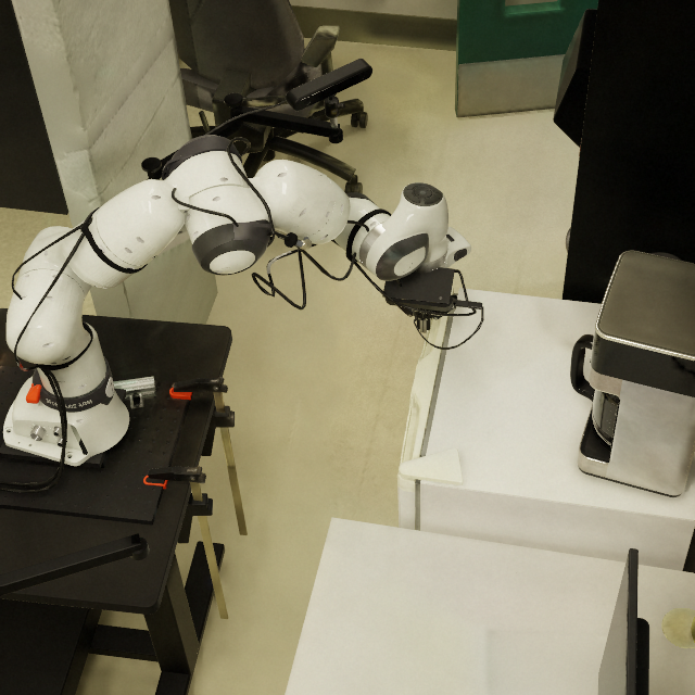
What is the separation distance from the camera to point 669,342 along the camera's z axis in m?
1.980

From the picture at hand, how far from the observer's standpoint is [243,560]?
3173 mm

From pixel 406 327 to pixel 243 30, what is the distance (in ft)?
3.033

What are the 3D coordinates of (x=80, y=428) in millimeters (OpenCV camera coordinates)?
(-457, 139, 2237)

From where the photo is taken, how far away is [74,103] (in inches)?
102.95

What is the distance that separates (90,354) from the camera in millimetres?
2157

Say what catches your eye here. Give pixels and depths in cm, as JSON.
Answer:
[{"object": "computer monitor", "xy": [624, 647], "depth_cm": 163.8}]

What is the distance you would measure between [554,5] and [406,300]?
2.010 m

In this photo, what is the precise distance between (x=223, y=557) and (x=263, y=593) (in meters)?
0.130

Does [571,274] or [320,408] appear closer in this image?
[571,274]

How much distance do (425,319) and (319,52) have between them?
46.95 inches

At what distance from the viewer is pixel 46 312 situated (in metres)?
1.998

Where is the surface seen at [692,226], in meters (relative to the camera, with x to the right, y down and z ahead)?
(0.627, -0.220, 2.374)

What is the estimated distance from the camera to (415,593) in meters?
2.260

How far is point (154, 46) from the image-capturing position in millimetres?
3000

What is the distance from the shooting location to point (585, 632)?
2196 millimetres

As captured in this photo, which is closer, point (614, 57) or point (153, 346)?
point (614, 57)

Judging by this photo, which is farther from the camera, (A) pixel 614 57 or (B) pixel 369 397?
(B) pixel 369 397
